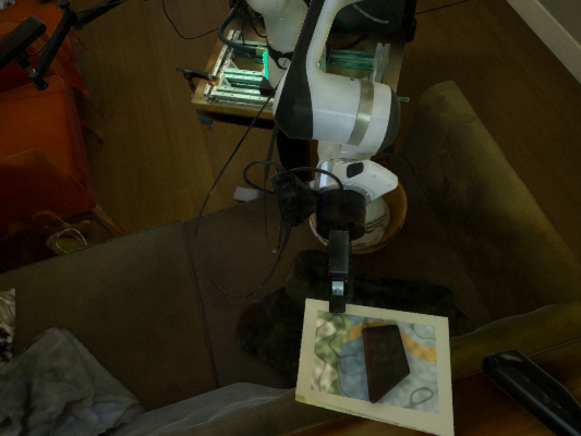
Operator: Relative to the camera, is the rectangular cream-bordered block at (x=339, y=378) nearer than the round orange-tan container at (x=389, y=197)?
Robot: yes
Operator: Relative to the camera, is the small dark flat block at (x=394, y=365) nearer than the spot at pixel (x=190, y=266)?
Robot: yes
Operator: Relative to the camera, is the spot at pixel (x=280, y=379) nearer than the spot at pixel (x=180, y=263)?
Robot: yes
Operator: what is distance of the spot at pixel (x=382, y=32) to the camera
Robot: Somewhere near 1.37m.
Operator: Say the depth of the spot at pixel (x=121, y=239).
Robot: 1.46m.
